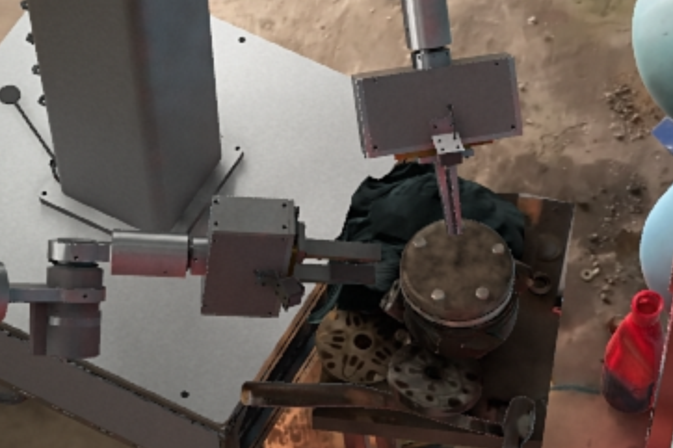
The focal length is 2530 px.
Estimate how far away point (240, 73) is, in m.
3.195
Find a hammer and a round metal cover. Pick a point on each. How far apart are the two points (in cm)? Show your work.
Hammer: at (311, 395), depth ≈ 270.1 cm
Round metal cover: at (454, 264), depth ≈ 267.2 cm
Difference across the image ≈ 20.8 cm
Depth difference = 270.1 − 267.2 = 2.9 cm
Total distance = √(difference across the image² + depth difference²) = √(20.8² + 2.9²) = 21.0 cm
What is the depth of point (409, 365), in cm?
272.9
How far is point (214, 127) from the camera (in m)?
3.040
